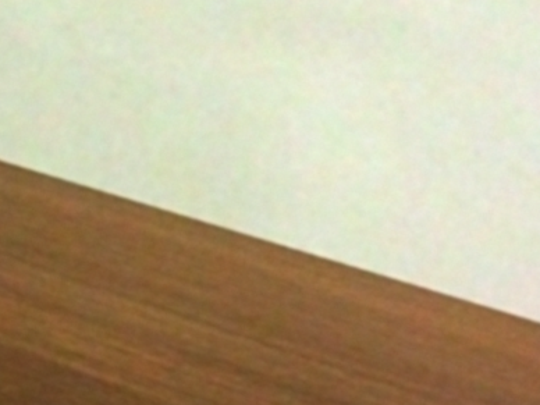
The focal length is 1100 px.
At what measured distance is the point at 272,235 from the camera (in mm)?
576

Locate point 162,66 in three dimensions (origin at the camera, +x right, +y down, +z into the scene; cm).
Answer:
(-5.4, -6.8, 55.1)

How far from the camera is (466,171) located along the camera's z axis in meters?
0.533

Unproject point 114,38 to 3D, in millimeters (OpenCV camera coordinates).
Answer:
(-77, -83, 552)

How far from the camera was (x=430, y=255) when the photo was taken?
1.825 ft

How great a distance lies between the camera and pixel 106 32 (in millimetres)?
552

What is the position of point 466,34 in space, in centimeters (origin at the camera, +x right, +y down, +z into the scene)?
(8.2, -7.2, 50.6)

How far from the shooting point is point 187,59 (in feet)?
1.792

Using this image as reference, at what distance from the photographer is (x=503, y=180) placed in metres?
0.531

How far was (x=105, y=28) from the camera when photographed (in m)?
0.551

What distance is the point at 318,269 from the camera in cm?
56.0

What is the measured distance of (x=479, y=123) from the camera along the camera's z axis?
52.2cm
